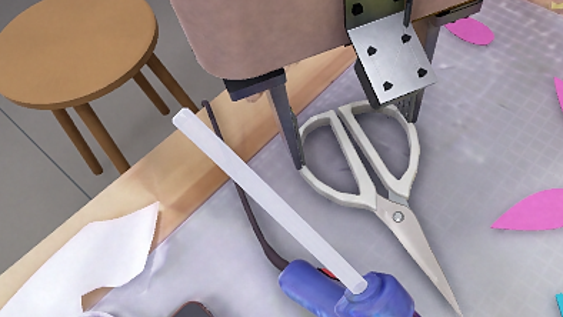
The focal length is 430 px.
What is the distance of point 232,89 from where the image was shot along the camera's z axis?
0.653 ft

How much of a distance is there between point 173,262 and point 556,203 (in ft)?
0.82

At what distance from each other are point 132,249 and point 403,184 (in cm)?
18.1

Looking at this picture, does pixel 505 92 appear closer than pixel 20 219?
Yes

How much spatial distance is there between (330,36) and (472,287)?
17.1 cm

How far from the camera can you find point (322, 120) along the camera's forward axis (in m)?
0.32

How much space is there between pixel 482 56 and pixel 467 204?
0.453 ft

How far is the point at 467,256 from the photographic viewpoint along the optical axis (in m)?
0.26

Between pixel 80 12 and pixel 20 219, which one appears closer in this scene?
pixel 80 12

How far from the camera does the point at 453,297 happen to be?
238mm

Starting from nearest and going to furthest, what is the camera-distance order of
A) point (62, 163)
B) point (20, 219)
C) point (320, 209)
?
point (320, 209) → point (20, 219) → point (62, 163)

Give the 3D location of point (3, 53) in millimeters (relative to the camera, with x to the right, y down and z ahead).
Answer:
(-518, -198, 901)

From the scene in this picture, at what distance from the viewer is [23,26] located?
939 millimetres

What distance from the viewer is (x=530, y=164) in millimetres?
283

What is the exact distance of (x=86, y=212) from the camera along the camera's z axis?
322 mm

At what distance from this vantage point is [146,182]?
32.8cm

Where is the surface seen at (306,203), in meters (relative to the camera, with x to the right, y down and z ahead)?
(0.018, 0.031, 0.295)
